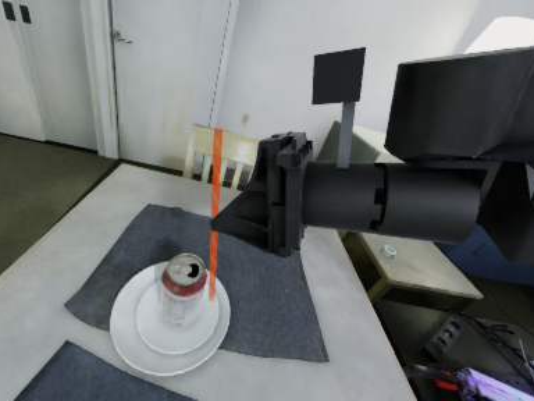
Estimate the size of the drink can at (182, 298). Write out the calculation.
Real size ≈ 12.2 cm
Opposite edges: (181, 326), (185, 253)
Size in the image = √((185 - 181)² + (326 - 253)²) = 73 px
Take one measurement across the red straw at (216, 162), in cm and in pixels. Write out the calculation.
Real size ≈ 9.3 cm
Opposite edges: (214, 216), (218, 128)
Size in the image = √((218 - 214)² + (216 - 128)²) = 88 px
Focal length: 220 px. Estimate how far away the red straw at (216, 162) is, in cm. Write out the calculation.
Depth = focal length × real size / size in the image = 220 × 9.3 / 88 = 23.3 cm
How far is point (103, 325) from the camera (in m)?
0.362
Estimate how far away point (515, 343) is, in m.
0.582
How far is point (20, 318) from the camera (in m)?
0.343
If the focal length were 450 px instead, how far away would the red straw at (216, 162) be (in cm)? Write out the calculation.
Depth = focal length × real size / size in the image = 450 × 9.3 / 88 = 47.6 cm
